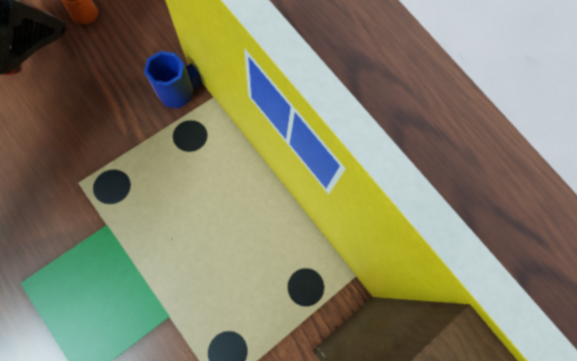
[INFO] measured depth of point x=473, y=220: 39.2 centimetres
[INFO] range to the toy room wall seen at x=232, y=206: 37.8 centimetres
[INFO] point x=47, y=189/point x=315, y=30 farther from lens: point x=315, y=30
[INFO] depth reading for the orange tapered cylinder seen at x=86, y=11: 41.7 centimetres
[INFO] more distant of point x=342, y=129 / point x=350, y=33: point x=350, y=33
[INFO] camera depth of point x=110, y=186: 37.7 centimetres
